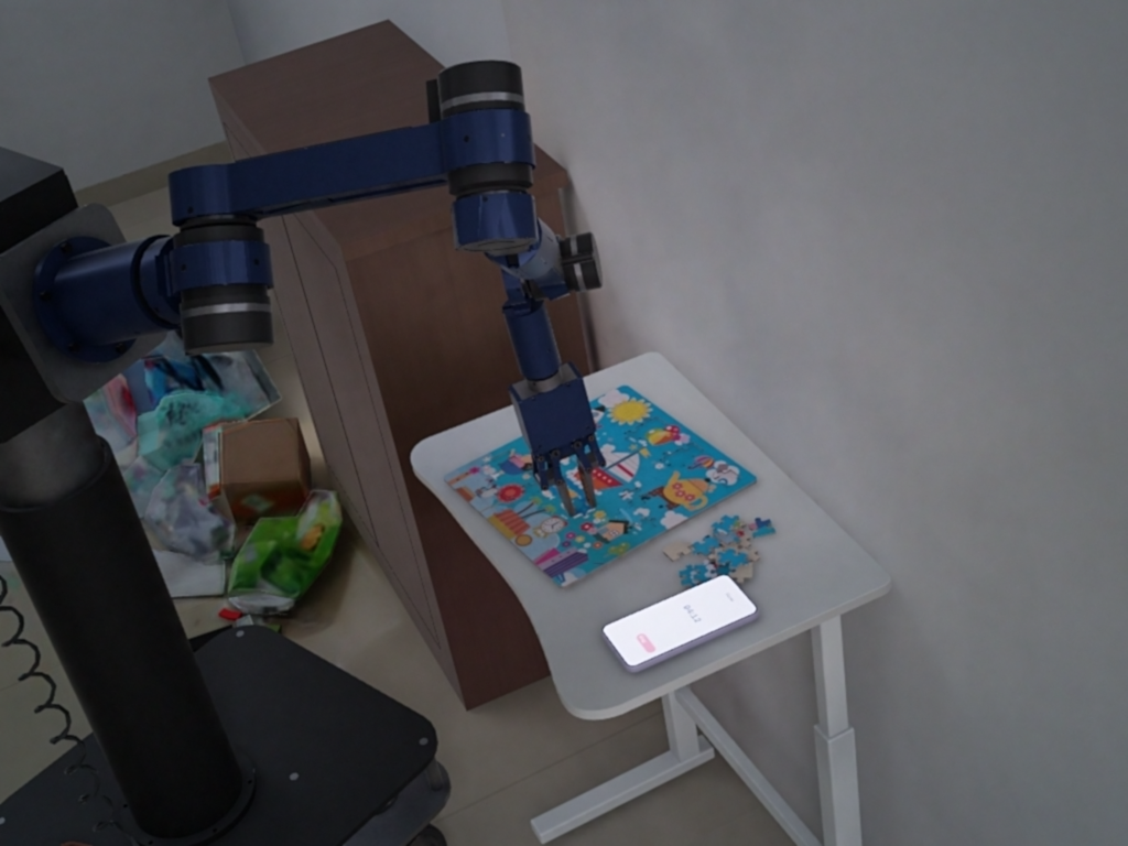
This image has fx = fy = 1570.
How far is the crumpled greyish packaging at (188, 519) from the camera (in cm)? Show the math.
Real size ≈ 13.5 cm
Endpoints: (158, 537), (214, 505)
Apparent size = √((214 - 158)² + (537 - 505)²) = 64 px
Depth = focal length × real size / apparent size = 1570 × 13.5 / 64 = 331.2 cm
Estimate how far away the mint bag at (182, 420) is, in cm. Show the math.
Real size ≈ 13.2 cm
Endpoints: (165, 396), (200, 444)
Apparent size = √((200 - 165)² + (444 - 396)²) = 59 px
Depth = focal length × real size / apparent size = 1570 × 13.2 / 59 = 351.3 cm
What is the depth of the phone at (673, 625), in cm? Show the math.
Real size ≈ 17.0 cm
Endpoints: (613, 652), (745, 594)
Apparent size = √((745 - 613)² + (652 - 594)²) = 144 px
Depth = focal length × real size / apparent size = 1570 × 17.0 / 144 = 185.3 cm
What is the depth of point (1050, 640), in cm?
153.2
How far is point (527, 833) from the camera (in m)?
2.579
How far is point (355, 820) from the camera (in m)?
2.152
